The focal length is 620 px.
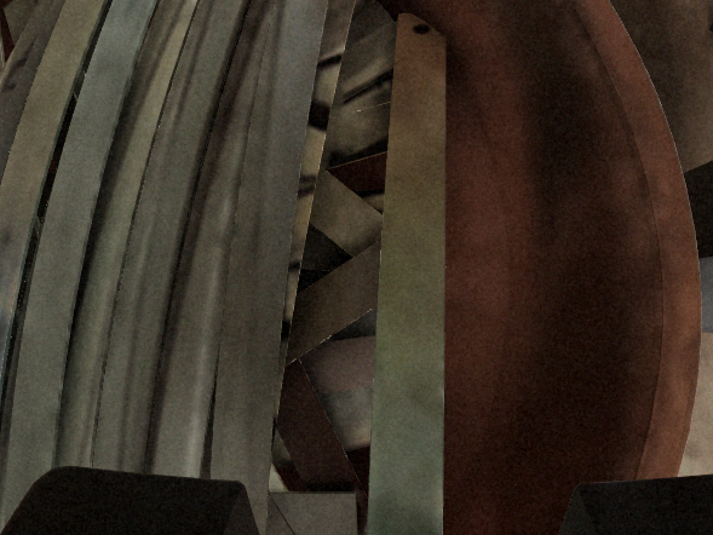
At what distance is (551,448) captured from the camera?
0.190 m

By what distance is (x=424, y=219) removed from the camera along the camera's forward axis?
0.197 metres

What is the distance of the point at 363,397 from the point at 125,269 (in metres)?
0.104

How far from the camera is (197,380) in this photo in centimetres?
20.7

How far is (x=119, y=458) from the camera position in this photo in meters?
0.199

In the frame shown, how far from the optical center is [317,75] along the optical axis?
0.224 meters

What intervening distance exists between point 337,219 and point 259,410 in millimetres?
81

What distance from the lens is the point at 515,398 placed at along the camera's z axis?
21.2 centimetres

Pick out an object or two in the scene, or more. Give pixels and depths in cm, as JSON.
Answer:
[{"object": "metal strip", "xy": [394, 438], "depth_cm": 16.5}]

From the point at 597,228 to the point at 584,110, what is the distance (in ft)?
0.125

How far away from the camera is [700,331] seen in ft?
0.521

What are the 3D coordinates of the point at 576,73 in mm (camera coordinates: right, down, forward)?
(69, -63, 184)

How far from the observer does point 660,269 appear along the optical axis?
0.529 feet

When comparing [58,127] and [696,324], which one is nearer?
[696,324]

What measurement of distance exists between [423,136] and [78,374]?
14.7 centimetres

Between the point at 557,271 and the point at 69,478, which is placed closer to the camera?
the point at 69,478

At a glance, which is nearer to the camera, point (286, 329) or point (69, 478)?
point (69, 478)

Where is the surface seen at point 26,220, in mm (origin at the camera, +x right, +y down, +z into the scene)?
(-122, -18, 208)
